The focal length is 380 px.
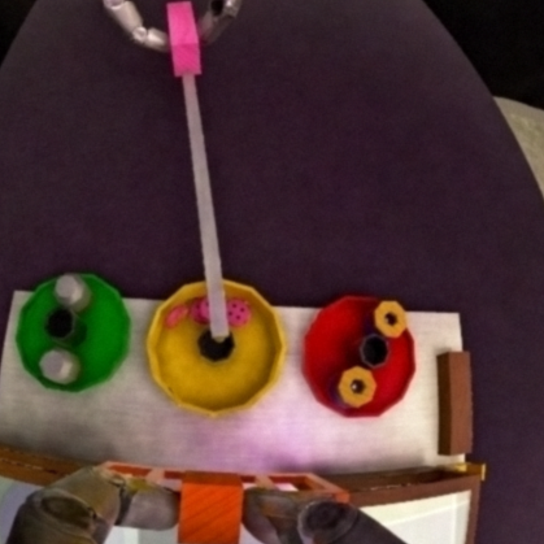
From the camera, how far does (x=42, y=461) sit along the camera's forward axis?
0.510ft

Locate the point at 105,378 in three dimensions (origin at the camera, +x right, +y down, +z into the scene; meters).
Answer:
(-0.092, 0.061, 0.193)

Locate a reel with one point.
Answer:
(362, 394)

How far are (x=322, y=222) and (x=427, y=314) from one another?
0.10m

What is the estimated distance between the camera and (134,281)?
231 millimetres

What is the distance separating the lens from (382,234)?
0.27 meters

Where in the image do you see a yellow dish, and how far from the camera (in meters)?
(199, 368), 0.209 meters

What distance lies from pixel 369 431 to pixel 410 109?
0.29 meters

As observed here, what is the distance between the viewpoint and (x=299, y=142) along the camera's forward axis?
294 mm

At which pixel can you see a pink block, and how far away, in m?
(185, 27), 0.215 m

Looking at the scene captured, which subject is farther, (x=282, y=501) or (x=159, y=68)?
(x=159, y=68)

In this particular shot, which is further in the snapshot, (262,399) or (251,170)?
(251,170)

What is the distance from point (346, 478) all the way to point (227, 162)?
227 mm

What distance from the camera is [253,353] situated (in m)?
0.22

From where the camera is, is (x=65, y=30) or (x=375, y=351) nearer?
(x=375, y=351)

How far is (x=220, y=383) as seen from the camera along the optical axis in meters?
0.21

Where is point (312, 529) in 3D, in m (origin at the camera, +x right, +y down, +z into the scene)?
(0.014, 0.066, 0.083)

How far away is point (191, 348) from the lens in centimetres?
21.2

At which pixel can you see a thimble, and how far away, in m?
[56,358], 0.176 m

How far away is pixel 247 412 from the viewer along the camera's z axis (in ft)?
0.68

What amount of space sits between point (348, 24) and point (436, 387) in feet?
1.31
